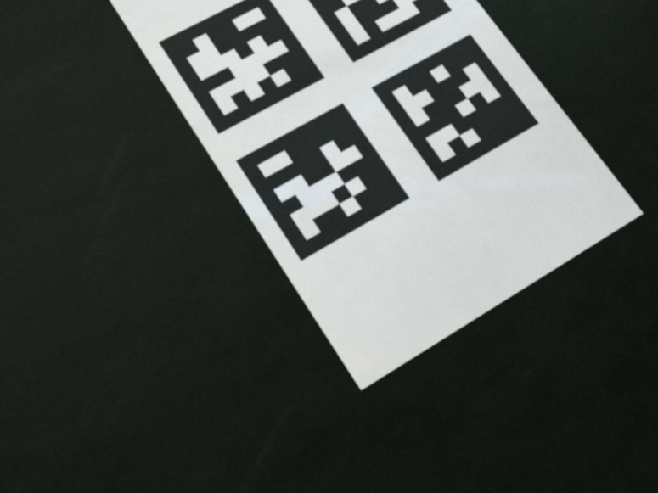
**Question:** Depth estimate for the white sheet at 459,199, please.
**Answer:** Around 0.419 metres.

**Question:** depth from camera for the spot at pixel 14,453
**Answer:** Around 0.386 metres.

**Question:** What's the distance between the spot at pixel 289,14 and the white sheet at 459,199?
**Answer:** Around 0.105 metres.

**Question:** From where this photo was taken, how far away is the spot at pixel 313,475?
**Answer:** Around 0.382 metres.

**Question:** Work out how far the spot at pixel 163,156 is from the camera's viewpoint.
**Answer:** Around 0.425 metres.

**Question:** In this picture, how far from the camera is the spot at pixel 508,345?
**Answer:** Around 0.398 metres.

